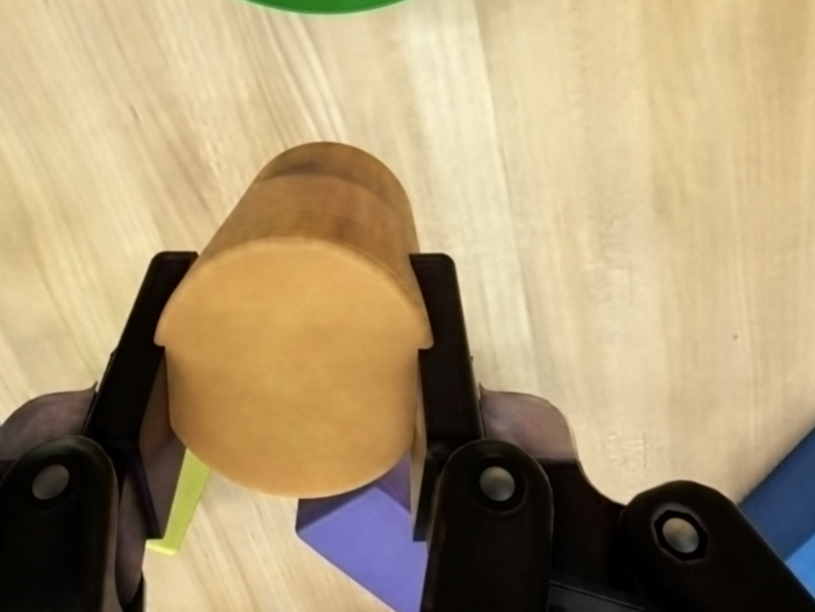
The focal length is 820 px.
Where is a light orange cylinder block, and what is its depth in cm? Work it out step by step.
Position in the image: (269, 319)
Endpoints: (155, 343), (424, 303)
Span in the image = sqrt((424 - 155)^2 + (343 - 303)^2) = 272 px
Actual span: about 3.6 cm
Distance from the camera = focal length * actual span / span in the image = 820 * 3.6 / 272 = 10.9 cm
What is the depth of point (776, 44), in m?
0.272
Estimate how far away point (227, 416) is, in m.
0.111
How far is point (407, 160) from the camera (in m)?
0.295
